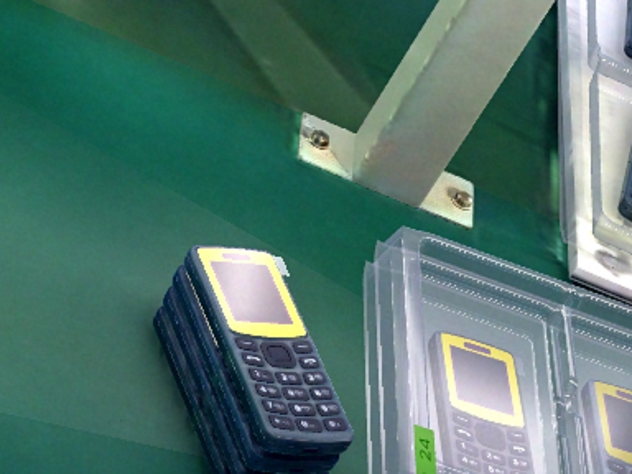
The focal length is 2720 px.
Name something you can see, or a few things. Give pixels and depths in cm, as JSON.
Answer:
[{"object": "metal upright post", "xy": [418, 137], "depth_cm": 145.5}]

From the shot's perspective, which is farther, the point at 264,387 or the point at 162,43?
the point at 162,43

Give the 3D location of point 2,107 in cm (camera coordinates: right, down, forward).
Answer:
(-16.0, -6.6, 138.8)

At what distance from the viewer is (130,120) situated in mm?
1429

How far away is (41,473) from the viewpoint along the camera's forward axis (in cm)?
121.2

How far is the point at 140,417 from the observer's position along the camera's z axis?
49.91 inches

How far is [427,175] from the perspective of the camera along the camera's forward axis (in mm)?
1471

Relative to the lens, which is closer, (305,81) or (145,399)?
(145,399)

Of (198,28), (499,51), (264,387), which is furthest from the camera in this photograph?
(198,28)

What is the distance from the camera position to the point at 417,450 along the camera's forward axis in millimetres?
1280

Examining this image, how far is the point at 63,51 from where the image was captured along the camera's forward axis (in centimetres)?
144.6

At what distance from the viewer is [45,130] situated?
54.75 inches

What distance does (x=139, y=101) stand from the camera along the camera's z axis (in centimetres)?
144.5

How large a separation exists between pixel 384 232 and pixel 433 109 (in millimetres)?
72

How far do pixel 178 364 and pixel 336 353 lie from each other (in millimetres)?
108

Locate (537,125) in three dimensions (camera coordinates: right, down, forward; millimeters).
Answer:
(130, -65, 1603)

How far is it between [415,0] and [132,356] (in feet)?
1.401

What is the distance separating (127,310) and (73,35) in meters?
0.206
